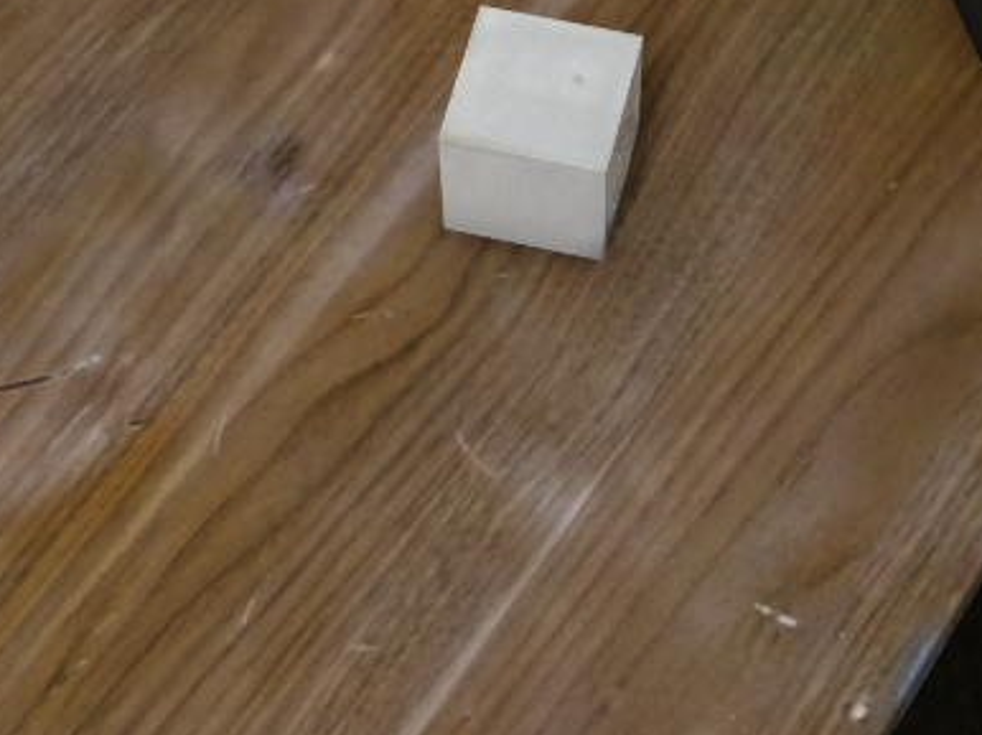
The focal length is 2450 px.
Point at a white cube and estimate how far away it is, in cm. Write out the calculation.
Pixel: (550, 118)
Endpoints: (516, 242), (560, 20)
Span in the image = √((560 - 516)² + (242 - 20)²) = 226 px
Actual span ≈ 7.3 cm
Distance = focal length × actual span / span in the image = 2450 × 7.3 / 226 = 79.1 cm
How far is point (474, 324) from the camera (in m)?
0.78
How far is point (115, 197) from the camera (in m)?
0.81
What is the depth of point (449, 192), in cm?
78.0
